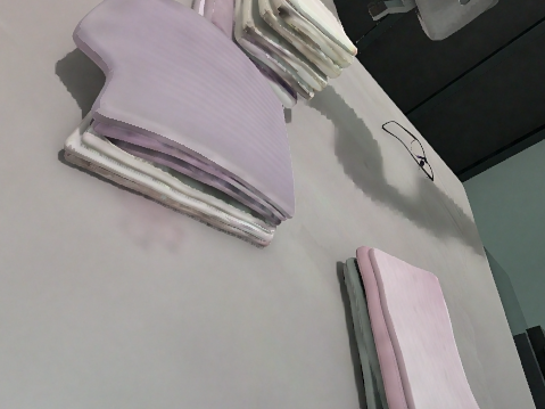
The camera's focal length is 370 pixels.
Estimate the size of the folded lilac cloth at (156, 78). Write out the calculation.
Actual size ≈ 16.6 cm
Opposite edges: (73, 37), (288, 145)
Size in the image = √((288 - 73)² + (145 - 37)²) = 241 px
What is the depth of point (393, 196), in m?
0.58
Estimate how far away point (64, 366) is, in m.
0.16
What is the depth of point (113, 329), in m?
0.18
